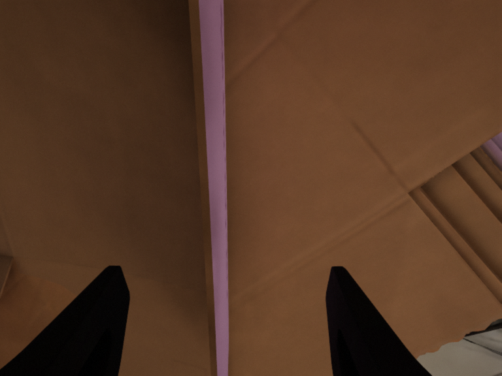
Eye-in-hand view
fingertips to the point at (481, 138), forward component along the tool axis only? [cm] approximately 8.9 cm
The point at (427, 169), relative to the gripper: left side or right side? right
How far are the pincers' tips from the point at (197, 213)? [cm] approximately 10.3 cm
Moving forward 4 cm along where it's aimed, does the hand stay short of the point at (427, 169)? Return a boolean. true
